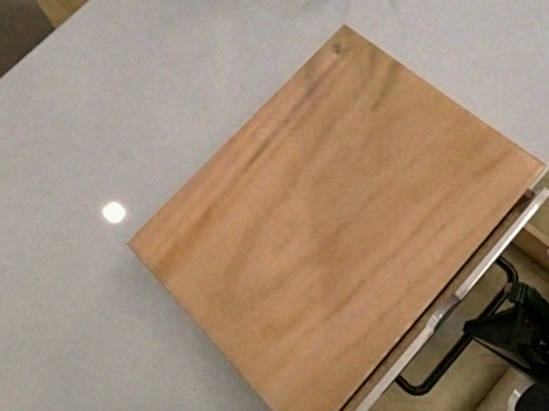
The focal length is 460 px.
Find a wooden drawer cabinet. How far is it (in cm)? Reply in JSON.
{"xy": [417, 230], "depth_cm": 44.8}
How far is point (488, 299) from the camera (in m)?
0.578
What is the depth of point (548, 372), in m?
0.400
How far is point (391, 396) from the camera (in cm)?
55.9
